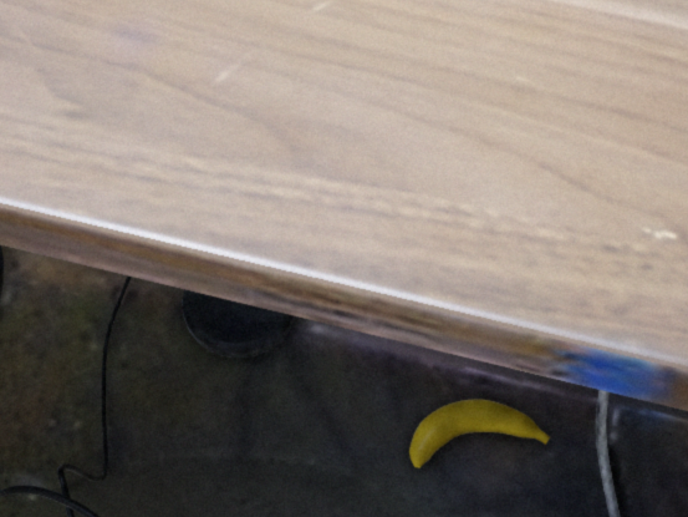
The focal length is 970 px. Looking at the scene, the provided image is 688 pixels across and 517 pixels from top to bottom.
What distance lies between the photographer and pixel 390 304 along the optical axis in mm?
241

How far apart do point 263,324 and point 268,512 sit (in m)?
0.219

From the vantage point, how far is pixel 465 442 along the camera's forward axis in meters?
1.126

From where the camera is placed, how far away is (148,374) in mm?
1165

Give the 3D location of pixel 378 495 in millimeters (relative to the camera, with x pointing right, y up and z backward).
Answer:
(39, -266, -1095)

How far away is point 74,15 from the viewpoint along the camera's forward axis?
283mm

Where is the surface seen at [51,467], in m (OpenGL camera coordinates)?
(-0.331, -0.236, -1.108)

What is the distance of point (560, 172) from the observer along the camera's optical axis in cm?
25.7

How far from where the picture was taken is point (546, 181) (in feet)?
0.840

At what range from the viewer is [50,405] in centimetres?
114.5

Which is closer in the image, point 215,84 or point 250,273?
point 250,273

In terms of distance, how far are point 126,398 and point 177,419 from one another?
6.7 cm

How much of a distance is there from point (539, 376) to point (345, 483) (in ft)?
0.878

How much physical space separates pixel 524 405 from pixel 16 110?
95.8 centimetres

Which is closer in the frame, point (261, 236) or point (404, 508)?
point (261, 236)

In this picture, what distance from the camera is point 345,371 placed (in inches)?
46.00

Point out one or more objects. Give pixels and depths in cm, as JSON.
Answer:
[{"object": "banana", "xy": [489, 417], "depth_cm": 110.6}]

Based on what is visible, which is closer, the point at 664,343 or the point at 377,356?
the point at 664,343
